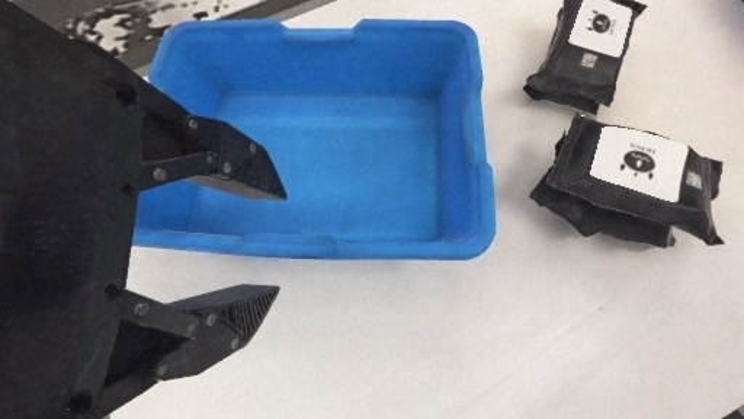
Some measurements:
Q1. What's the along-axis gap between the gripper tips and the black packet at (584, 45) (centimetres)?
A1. About 11.6 cm

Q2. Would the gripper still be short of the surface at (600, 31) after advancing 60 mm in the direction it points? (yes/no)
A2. Yes

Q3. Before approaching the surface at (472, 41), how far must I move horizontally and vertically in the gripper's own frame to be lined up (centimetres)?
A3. Right 15.8 cm / up 19.0 cm

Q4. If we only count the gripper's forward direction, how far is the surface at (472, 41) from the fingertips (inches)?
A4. About 3.0 in

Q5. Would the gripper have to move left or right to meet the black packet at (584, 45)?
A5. Right

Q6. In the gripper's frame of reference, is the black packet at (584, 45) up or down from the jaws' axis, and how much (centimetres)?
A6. Up 20.4 cm

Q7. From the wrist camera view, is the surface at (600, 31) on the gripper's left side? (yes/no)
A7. No

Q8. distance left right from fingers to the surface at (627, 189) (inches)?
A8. Right 10.7 in

